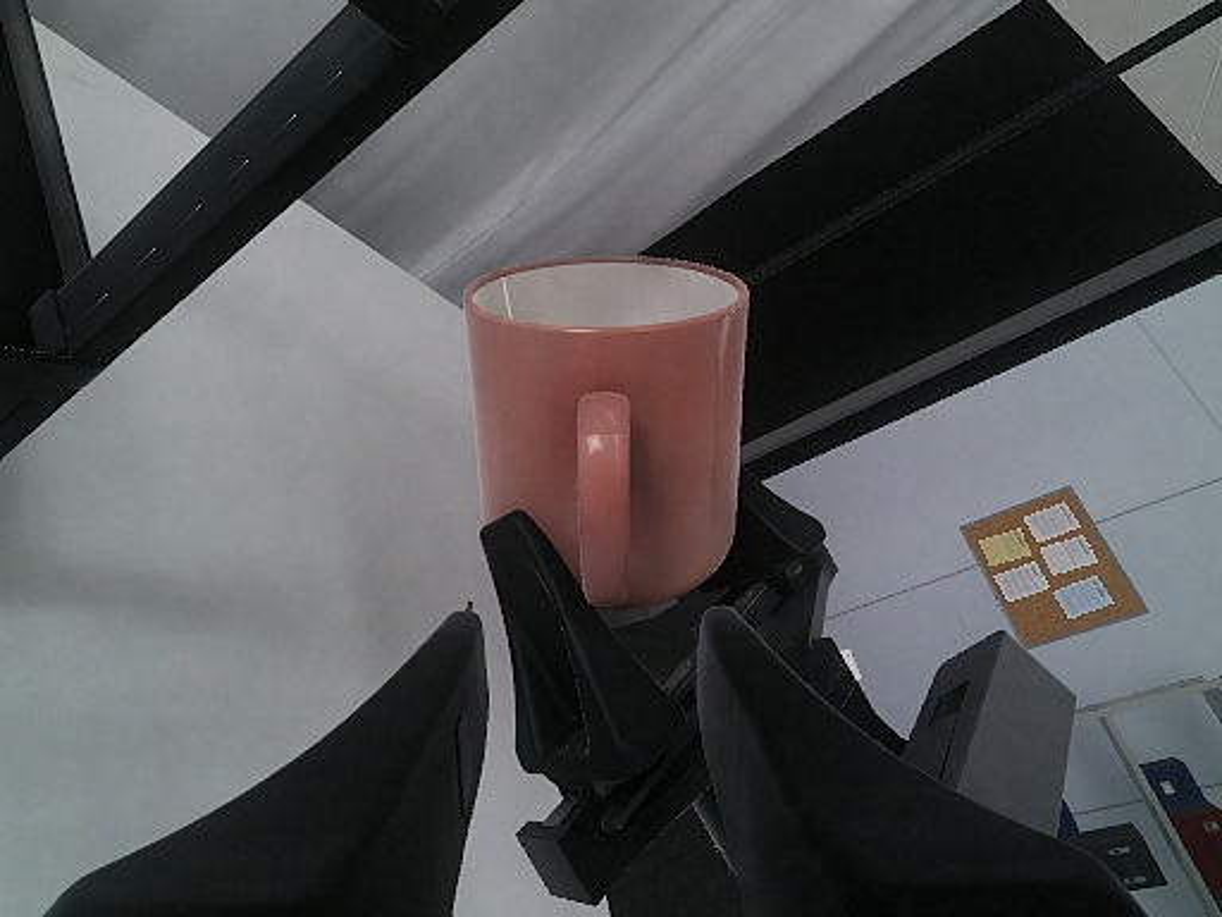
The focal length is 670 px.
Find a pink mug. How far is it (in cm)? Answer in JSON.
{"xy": [562, 431], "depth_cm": 16.9}
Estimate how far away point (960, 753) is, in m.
0.150
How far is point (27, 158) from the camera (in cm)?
21.5
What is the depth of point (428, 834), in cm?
7.9
